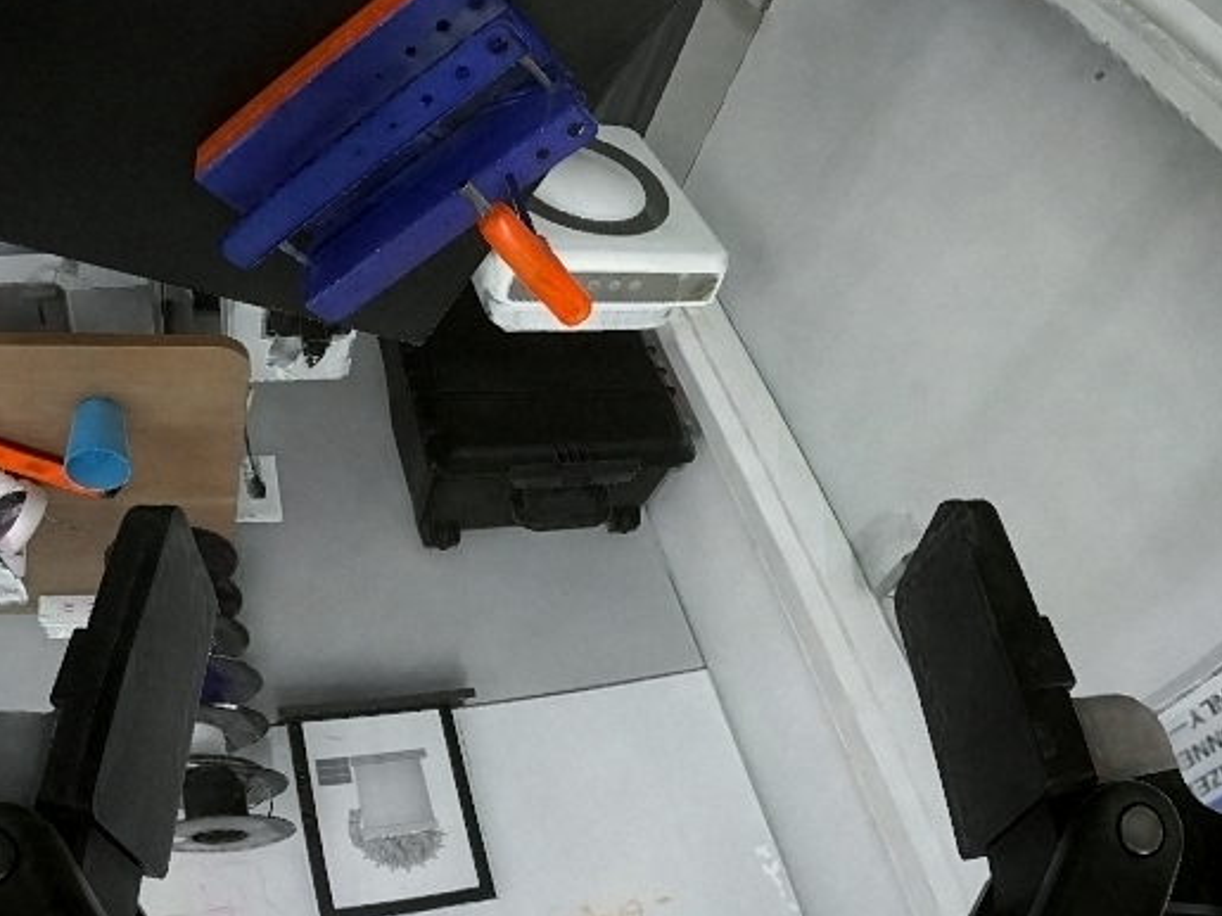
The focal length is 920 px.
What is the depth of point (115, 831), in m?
0.071
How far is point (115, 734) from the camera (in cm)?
7.5
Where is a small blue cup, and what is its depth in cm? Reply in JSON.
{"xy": [88, 444], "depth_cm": 90.6}
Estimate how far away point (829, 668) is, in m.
1.276
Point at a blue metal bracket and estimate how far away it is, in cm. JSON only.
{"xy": [397, 88], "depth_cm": 47.4}
